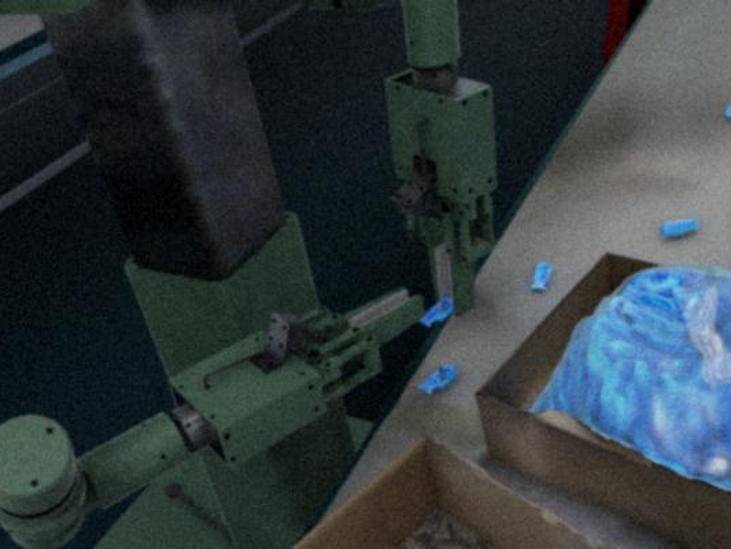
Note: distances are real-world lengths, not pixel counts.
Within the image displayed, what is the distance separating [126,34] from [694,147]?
789mm

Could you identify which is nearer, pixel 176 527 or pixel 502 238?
pixel 502 238

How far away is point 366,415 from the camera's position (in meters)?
1.907

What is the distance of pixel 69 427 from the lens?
205.0cm

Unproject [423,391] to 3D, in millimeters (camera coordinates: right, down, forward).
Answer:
(58, 117, 843)

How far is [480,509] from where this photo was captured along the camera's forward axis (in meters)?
0.661

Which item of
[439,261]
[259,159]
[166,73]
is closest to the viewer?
[166,73]

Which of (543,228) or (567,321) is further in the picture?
(543,228)

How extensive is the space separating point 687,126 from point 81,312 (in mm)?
1843

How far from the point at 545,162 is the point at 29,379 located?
5.312ft

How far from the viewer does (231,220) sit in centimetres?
83.3

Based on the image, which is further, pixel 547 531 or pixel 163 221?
pixel 163 221

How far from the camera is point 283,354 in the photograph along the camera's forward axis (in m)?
0.690

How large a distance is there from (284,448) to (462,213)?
387mm

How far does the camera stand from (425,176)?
73.1 cm

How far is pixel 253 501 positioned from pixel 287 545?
7.7cm

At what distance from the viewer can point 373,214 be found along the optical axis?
2.653 meters

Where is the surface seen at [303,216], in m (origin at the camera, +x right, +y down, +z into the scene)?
(-0.200, -0.189, 2.724)

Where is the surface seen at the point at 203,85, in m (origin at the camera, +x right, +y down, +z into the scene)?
(-0.148, -0.173, 0.771)

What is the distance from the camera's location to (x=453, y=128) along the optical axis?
2.248ft

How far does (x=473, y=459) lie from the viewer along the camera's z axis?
2.488ft

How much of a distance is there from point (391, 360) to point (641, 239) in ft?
3.661

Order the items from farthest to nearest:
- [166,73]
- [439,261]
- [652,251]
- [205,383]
[652,251]
[439,261]
[166,73]
[205,383]
